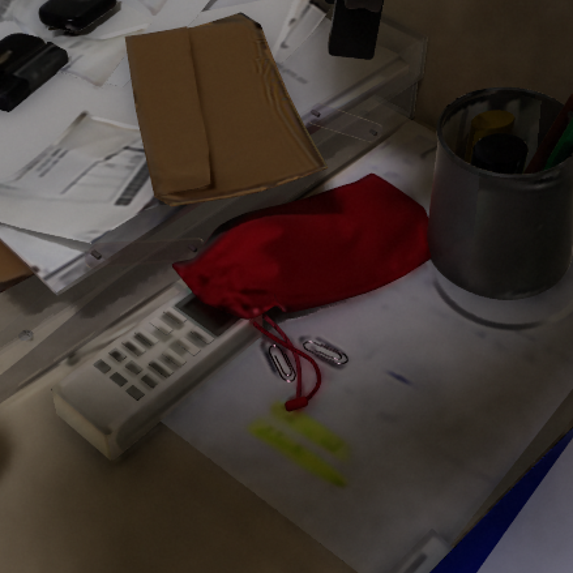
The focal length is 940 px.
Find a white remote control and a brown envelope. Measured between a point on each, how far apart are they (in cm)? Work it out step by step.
White remote control: pixel (129, 397), depth ~ 47.0 cm
Brown envelope: pixel (231, 107), depth ~ 59.1 cm
Offset across the image ~ 15.8 cm
Depth offset = 59.1 - 47.0 = 12.1 cm
Total distance = sqrt(offset across the image**2 + depth offset**2) = sqrt(15.8**2 + 12.1**2) = 19.9 cm
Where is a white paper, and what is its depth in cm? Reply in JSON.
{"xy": [432, 458], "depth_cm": 48.0}
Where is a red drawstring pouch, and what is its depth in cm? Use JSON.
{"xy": [260, 259], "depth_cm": 52.1}
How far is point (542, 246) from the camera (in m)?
0.546
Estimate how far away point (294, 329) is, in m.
0.539
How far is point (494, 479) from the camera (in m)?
0.473
